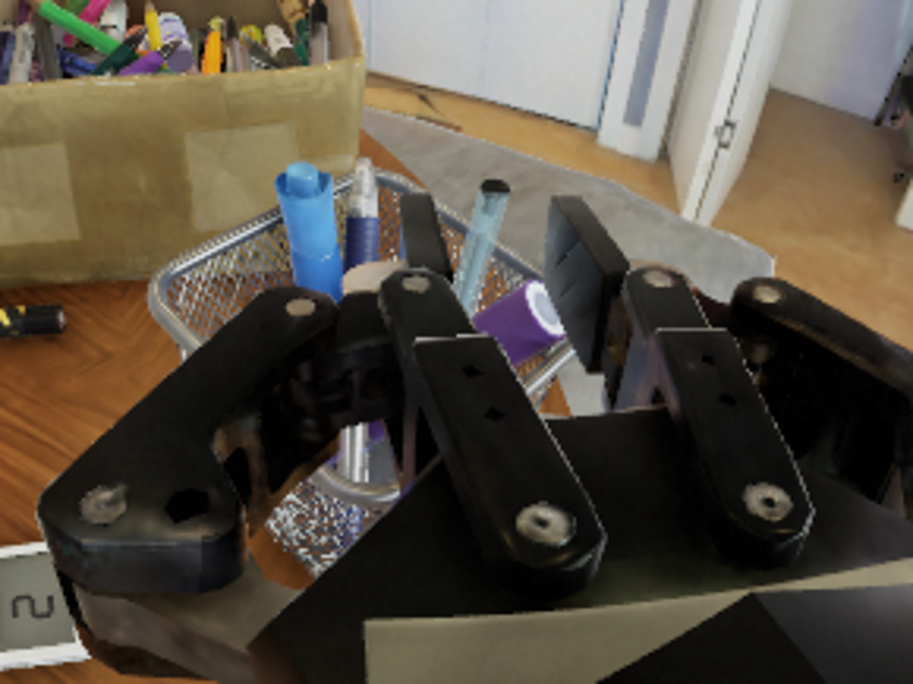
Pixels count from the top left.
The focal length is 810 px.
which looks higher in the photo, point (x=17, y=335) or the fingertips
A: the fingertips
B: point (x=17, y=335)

A

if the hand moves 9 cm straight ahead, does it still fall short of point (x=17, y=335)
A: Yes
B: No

A

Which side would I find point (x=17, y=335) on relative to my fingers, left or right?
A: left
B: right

A

